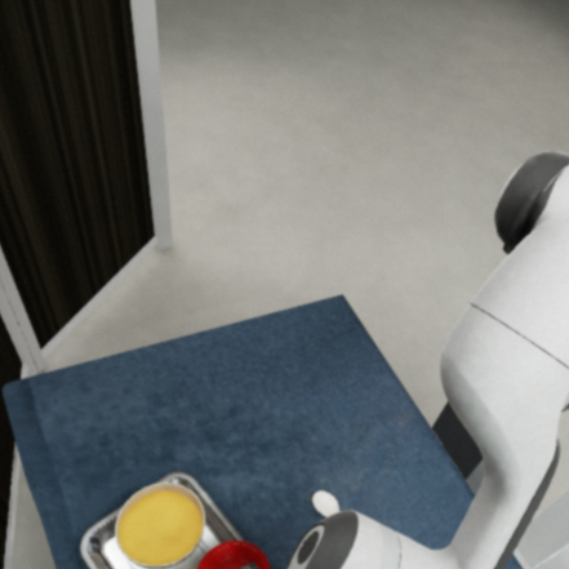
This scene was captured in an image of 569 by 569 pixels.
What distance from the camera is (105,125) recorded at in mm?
1695

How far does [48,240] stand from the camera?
1.65 metres

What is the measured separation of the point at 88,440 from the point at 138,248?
1258 mm

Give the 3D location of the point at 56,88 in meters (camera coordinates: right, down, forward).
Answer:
(-0.513, -0.440, 1.483)

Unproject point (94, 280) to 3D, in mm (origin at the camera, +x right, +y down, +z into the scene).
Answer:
(-584, -2, 1929)

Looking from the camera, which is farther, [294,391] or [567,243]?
[294,391]

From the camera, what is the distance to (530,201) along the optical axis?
1.659 ft

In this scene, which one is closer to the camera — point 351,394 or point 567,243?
point 567,243

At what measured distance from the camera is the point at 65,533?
2.678 feet

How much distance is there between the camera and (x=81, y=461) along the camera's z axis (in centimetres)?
89.1

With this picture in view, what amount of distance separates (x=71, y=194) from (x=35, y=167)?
167mm

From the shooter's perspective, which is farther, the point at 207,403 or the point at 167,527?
the point at 207,403

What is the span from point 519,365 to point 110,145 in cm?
153.9

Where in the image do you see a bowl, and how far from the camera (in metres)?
[147,521], 0.791 metres

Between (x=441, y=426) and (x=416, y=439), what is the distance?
28.1 centimetres

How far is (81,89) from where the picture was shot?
156.2 centimetres

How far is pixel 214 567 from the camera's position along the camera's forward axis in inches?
30.07

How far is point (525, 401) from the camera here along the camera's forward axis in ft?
1.40
